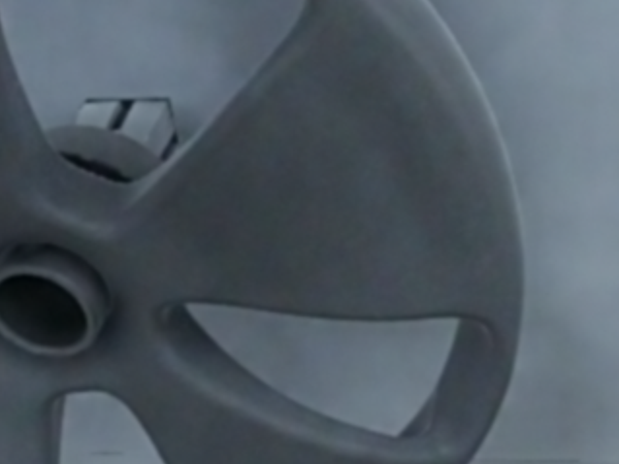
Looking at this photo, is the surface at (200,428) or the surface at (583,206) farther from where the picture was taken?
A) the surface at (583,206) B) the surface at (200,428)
A)
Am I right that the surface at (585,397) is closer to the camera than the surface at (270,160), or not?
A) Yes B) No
B)
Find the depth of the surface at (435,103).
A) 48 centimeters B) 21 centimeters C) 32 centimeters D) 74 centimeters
B)
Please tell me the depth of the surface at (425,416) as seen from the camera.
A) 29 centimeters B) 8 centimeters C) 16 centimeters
A)
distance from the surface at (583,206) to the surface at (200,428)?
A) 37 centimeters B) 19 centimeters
B)
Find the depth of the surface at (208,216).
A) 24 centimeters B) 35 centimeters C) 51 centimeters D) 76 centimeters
A)
